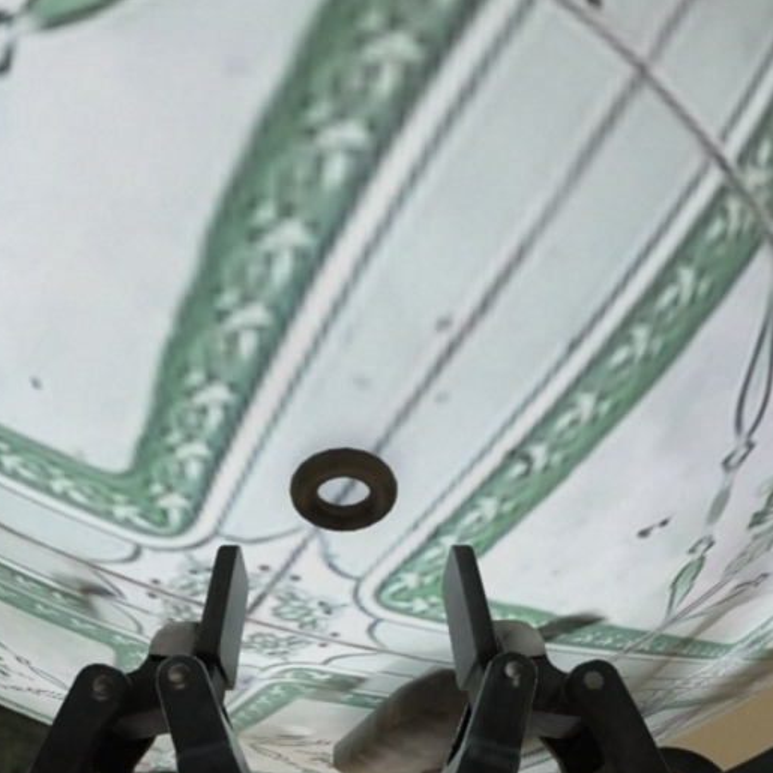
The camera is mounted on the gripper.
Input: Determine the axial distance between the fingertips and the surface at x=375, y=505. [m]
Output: Approximately 0.033 meters
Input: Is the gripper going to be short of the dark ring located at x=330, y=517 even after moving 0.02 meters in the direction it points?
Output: Yes
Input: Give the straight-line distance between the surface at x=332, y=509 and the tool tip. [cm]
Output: Approximately 4.1 centimeters
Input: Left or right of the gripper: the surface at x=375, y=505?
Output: Right
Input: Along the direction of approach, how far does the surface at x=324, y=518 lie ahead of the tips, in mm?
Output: Approximately 33 millimeters
